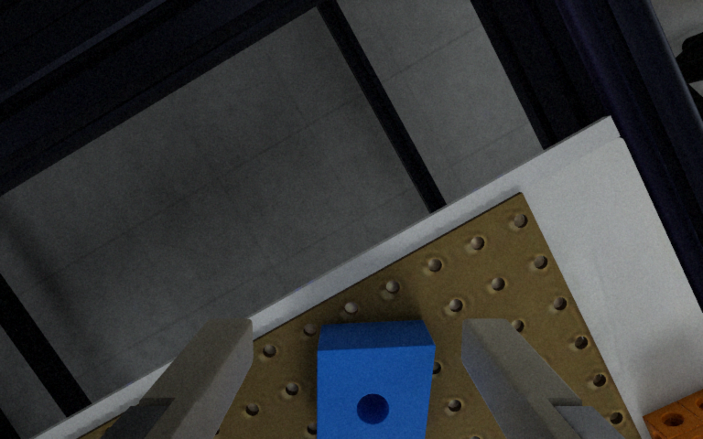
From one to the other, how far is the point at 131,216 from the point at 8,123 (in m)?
1.098

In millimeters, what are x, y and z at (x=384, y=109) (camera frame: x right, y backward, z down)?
(84, -1039, -278)

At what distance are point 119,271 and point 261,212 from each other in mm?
463

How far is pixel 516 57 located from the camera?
286 millimetres

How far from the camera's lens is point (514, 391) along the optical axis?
0.105 m

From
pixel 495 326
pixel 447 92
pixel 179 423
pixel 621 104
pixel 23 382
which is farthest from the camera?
pixel 23 382

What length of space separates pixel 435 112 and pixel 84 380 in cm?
133.9

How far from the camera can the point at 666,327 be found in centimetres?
23.1

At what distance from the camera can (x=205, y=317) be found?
1.254 meters

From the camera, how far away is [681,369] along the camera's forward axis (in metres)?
0.234

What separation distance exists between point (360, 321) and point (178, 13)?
0.189 metres

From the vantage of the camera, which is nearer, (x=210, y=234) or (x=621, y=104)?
(x=621, y=104)

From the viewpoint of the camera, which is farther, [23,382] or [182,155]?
[23,382]

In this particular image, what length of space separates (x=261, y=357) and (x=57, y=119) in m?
0.168

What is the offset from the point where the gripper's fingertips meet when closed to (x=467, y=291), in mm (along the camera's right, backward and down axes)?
(60, -69, -7)

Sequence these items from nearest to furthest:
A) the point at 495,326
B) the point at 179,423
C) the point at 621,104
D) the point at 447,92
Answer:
the point at 179,423
the point at 495,326
the point at 621,104
the point at 447,92

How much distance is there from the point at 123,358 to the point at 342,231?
0.784 metres

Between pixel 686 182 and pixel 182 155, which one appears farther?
pixel 182 155

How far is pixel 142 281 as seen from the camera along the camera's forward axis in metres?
1.238

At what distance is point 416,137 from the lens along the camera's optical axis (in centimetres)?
119.2

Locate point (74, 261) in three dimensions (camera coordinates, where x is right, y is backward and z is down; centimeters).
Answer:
(-82.5, -122.8, 12.4)

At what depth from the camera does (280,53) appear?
1.158m

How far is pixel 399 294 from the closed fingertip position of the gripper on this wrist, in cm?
7.3

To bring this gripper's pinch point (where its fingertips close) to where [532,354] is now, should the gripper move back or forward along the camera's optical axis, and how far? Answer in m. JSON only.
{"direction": "back", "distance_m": 0.031}

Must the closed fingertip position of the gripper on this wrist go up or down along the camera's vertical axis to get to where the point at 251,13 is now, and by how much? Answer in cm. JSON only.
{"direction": "up", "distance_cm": 15.5}

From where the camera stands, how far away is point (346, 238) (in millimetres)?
1227

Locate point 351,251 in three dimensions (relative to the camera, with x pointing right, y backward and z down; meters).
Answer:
(-0.001, -1.232, 0.094)
